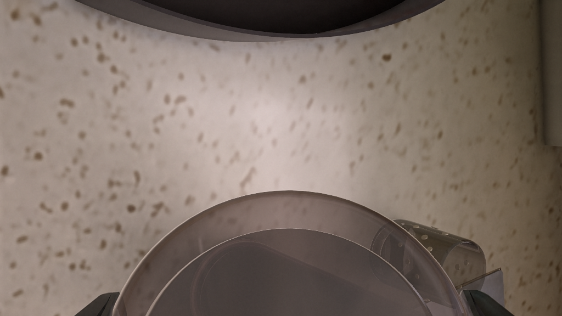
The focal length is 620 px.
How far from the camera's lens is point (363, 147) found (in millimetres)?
404

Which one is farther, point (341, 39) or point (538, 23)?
point (538, 23)

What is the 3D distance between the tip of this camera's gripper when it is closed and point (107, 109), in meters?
0.233

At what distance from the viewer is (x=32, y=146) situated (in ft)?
0.961

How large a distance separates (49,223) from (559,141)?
1.289ft

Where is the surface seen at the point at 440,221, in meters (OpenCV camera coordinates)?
(0.117, 0.047, 0.452)

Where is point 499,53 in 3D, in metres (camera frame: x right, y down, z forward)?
(0.165, -0.079, 0.467)

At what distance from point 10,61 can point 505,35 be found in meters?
0.351

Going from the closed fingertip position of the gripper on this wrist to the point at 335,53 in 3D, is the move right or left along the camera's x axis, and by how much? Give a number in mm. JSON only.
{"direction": "right", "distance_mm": 33}

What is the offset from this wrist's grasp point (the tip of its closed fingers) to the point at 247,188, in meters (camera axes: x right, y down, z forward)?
(-0.020, -0.009, 0.259)

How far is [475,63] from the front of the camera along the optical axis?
1.486ft

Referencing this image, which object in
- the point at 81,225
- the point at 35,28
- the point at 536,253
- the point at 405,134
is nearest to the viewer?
the point at 35,28

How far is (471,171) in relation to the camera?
46.4 centimetres

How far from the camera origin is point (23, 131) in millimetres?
290

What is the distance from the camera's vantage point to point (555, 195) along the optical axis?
1.724 feet

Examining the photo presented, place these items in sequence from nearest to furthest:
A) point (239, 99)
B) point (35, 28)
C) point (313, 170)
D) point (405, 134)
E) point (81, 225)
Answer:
point (35, 28)
point (81, 225)
point (239, 99)
point (313, 170)
point (405, 134)

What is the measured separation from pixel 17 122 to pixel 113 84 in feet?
0.162

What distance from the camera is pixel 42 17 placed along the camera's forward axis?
289 millimetres

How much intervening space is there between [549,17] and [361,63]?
18.5cm

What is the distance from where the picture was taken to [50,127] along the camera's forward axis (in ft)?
0.973

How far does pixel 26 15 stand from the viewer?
285mm

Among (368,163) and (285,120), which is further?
(368,163)

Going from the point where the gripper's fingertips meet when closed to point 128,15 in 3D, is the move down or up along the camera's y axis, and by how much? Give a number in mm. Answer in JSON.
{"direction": "up", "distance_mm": 95}

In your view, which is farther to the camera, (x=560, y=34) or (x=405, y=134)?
(x=560, y=34)

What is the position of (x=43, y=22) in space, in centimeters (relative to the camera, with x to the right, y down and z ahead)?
(-11.1, -6.3, 29.0)

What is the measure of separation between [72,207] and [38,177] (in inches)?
0.88

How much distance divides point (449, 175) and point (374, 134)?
0.262 feet
